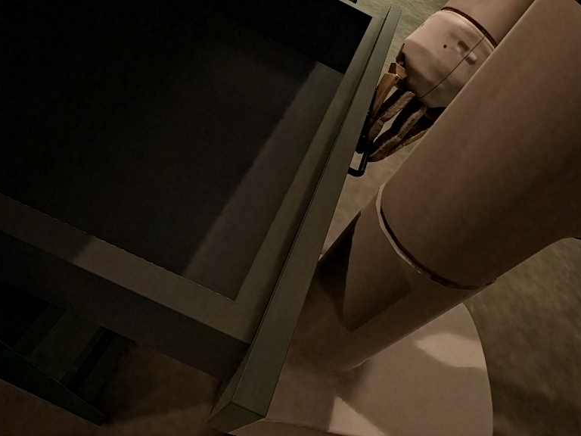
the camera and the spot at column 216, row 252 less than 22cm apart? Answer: Nope
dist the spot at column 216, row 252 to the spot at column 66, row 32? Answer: It's about 37.3cm.
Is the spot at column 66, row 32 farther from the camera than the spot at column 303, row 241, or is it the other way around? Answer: It's the spot at column 66, row 32.
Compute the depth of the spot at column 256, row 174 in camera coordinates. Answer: 40.0cm.
